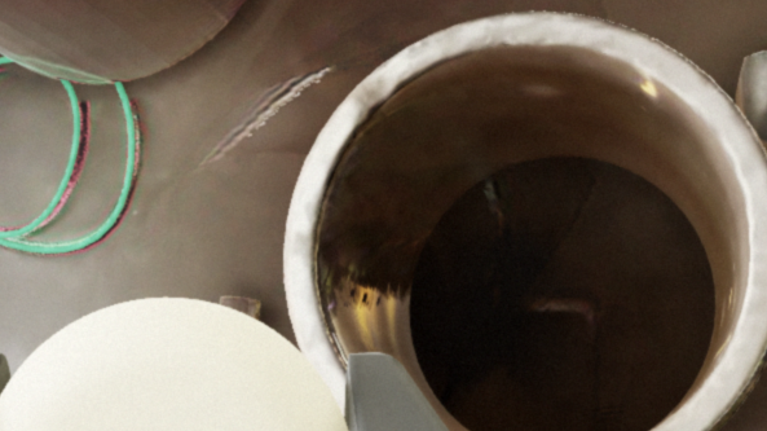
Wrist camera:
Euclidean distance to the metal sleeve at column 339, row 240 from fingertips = 11 inches
